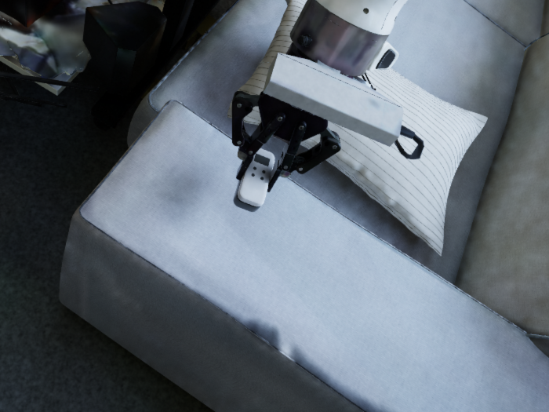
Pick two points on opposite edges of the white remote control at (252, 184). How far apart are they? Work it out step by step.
Physical size ≈ 8.1 cm
Edge pixels: (245, 210), (263, 150)
Size in the image = √((263 − 245)² + (210 − 150)²) = 63 px
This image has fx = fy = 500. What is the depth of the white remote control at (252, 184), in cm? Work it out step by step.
Distance = focal length × physical size / size in the image = 500 × 8.1 / 63 = 64.3 cm
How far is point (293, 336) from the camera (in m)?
0.61
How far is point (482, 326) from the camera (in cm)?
69.0
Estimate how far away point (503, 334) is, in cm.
69.3
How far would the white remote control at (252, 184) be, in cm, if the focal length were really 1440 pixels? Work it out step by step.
Distance = focal length × physical size / size in the image = 1440 × 8.1 / 63 = 185.1 cm
